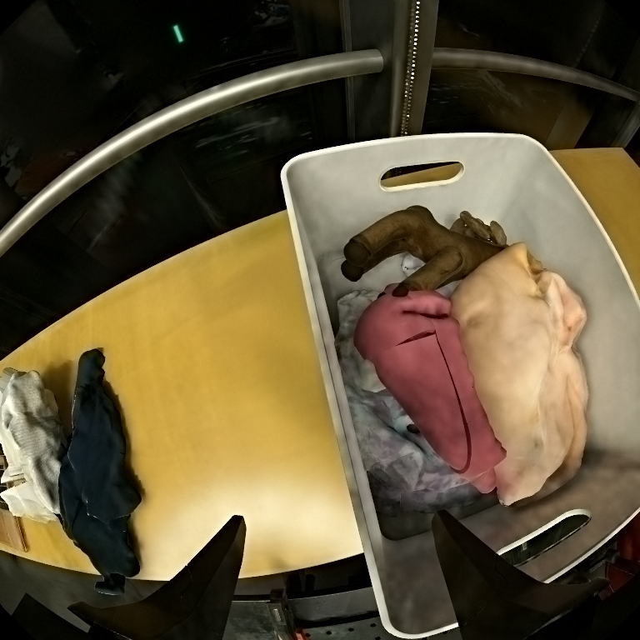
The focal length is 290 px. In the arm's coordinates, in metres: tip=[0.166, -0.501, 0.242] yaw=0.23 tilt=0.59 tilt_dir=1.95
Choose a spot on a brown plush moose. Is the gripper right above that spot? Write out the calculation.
Brown plush moose: pixel (433, 242)
Spot straight below the gripper: (346, 462)
Error right in the picture: about 0.099 m
Error up in the picture: about 0.219 m
Picture right, in the arm's axes = (cos(yaw), sin(yaw)) = (cos(0.23), sin(0.23)) = (0.974, 0.228)
Picture up, in the arm's axes = (-sin(yaw), cos(yaw)) = (-0.228, 0.974)
Move = error right * picture right + error up * picture up = 0.099 * (0.974, 0.228) + 0.219 * (-0.228, 0.974) = (0.046, 0.236) m
Target = tip + move = (0.166, -0.501) + (0.046, 0.236) = (0.212, -0.265) m
Distance to move = sqrt(0.046^2 + 0.236^2) = 0.240 m
Lined up (within 0.02 m)? 0.240 >= 0.02, so no
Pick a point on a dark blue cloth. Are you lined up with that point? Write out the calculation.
Dark blue cloth: pixel (111, 504)
Spot straight below the gripper: (346, 462)
Error right in the picture: about -0.281 m
Error up in the picture: about -0.082 m
Picture right, in the arm's axes = (cos(yaw), sin(yaw)) = (cos(0.23), sin(0.23)) = (0.974, 0.228)
Picture up, in the arm's axes = (-sin(yaw), cos(yaw)) = (-0.228, 0.974)
Move = error right * picture right + error up * picture up = -0.281 * (0.974, 0.228) + (-0.082) * (-0.228, 0.974) = (-0.255, -0.144) m
Target = tip + move = (0.166, -0.501) + (-0.255, -0.144) = (-0.089, -0.645) m
Distance to move = sqrt((-0.255)^2 + (-0.144)^2) = 0.293 m
Lined up (within 0.02 m)? 0.293 >= 0.02, so no
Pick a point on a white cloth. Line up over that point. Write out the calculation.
White cloth: pixel (43, 453)
Spot straight below the gripper: (346, 462)
Error right in the picture: about -0.400 m
Error up in the picture: about -0.042 m (measured in the arm's xy plane; from this camera angle, the point appears above the landing spot)
Picture right, in the arm's axes = (cos(yaw), sin(yaw)) = (cos(0.23), sin(0.23)) = (0.974, 0.228)
Picture up, in the arm's axes = (-sin(yaw), cos(yaw)) = (-0.228, 0.974)
Move = error right * picture right + error up * picture up = -0.400 * (0.974, 0.228) + (-0.042) * (-0.228, 0.974) = (-0.380, -0.132) m
Target = tip + move = (0.166, -0.501) + (-0.380, -0.132) = (-0.214, -0.633) m
Distance to move = sqrt((-0.380)^2 + (-0.132)^2) = 0.402 m
Lined up before the move (within 0.02 m)? 0.402 >= 0.02, so no
